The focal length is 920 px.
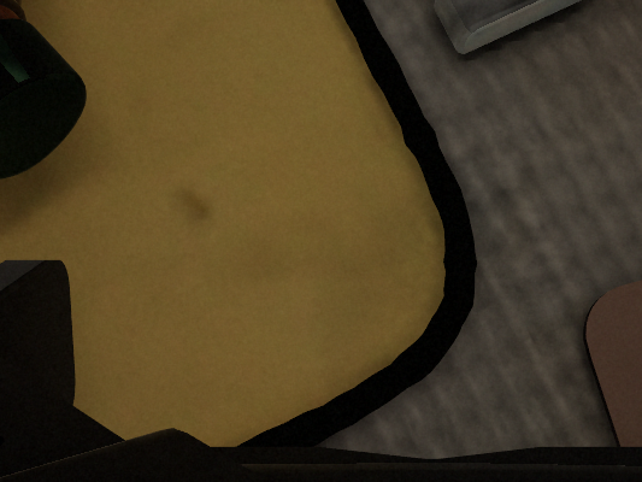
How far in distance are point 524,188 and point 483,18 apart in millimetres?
43

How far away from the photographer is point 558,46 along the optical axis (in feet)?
0.778

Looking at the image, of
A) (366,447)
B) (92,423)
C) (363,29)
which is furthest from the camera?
(363,29)

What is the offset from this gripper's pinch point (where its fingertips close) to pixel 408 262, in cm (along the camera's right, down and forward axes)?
(1.2, -0.6, 9.0)

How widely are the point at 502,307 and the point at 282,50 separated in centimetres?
8.4

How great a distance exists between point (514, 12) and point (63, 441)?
19.8cm

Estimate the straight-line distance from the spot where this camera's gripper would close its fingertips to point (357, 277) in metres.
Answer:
0.088

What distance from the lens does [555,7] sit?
0.234m

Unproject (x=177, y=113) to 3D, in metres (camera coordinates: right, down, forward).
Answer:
(-0.035, -0.031, 0.228)

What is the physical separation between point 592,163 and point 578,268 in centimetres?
2.7

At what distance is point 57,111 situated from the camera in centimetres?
19.3

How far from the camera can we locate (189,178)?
22.3 cm

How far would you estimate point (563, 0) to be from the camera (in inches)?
9.13

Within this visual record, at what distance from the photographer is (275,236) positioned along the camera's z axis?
220 mm

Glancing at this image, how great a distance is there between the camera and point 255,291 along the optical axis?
0.217m

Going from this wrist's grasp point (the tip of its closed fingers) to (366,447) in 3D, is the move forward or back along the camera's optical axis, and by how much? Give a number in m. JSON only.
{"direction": "forward", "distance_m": 0.081}

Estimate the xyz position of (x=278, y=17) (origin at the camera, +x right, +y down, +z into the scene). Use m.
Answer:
(-0.011, -0.057, 0.235)

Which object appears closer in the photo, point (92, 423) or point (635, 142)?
point (92, 423)

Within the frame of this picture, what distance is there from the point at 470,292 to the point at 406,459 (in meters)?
0.159

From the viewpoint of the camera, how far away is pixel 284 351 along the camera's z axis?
0.213 metres

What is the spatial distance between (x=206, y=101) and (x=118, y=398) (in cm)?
7.4

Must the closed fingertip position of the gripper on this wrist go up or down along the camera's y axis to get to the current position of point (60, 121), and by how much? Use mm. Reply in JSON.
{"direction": "up", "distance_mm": 37}

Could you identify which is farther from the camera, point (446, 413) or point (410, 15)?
point (410, 15)

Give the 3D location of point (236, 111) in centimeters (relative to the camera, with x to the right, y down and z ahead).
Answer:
(-2.1, -3.2, 22.8)

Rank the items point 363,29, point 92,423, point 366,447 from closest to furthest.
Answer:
point 92,423, point 366,447, point 363,29

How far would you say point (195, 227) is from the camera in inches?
8.66
